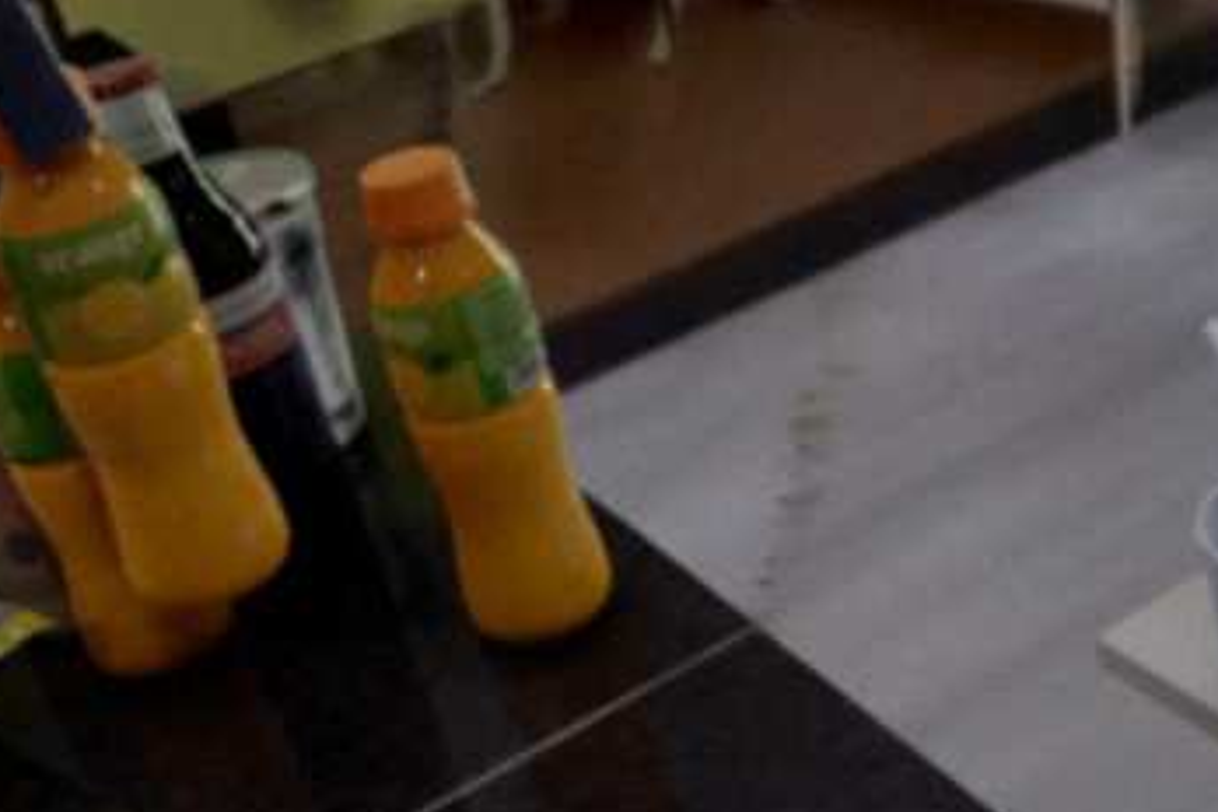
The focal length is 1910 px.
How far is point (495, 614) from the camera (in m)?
0.618
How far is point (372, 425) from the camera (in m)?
0.794
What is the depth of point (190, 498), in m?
0.561
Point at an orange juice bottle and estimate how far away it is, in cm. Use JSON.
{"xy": [99, 285], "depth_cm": 52.7}
